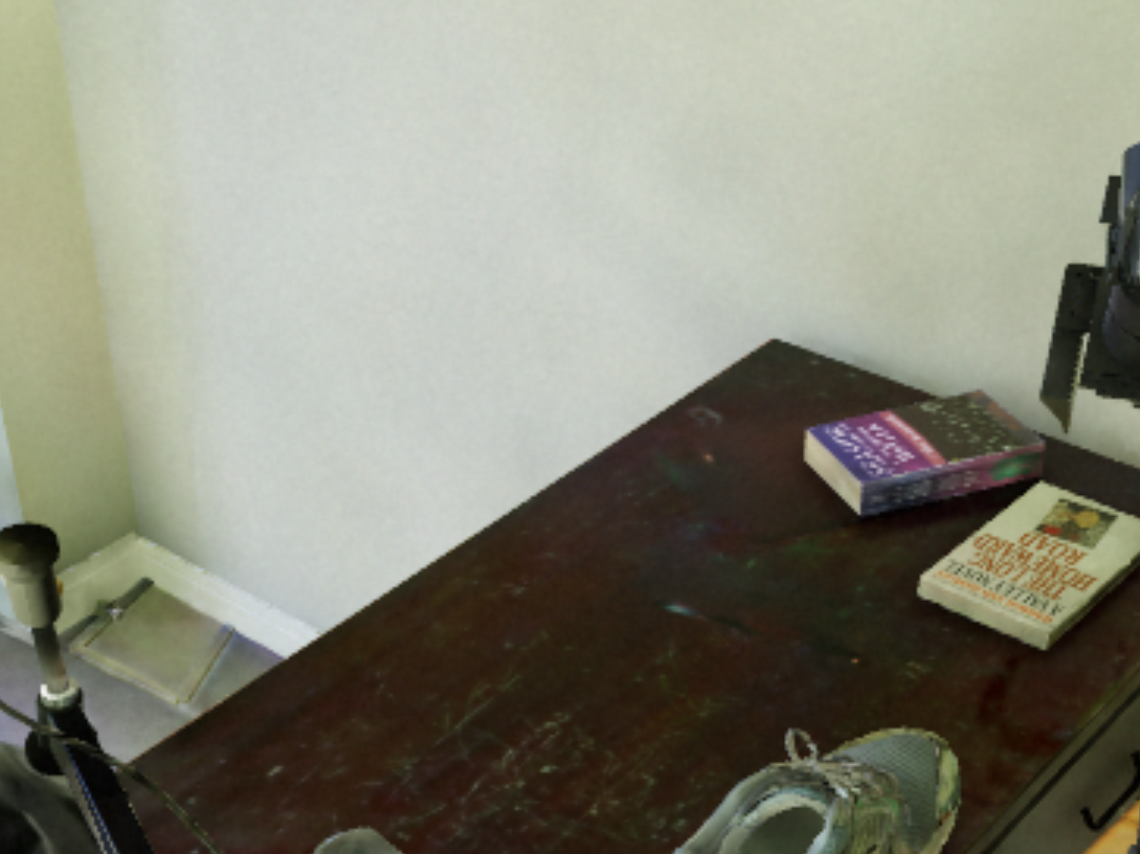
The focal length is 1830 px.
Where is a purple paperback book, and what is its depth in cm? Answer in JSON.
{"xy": [880, 447], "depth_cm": 150.2}
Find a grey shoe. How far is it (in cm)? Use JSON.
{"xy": [890, 817], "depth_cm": 110.9}
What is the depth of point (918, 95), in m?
1.534
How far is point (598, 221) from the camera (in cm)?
184.1
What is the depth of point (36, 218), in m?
2.382
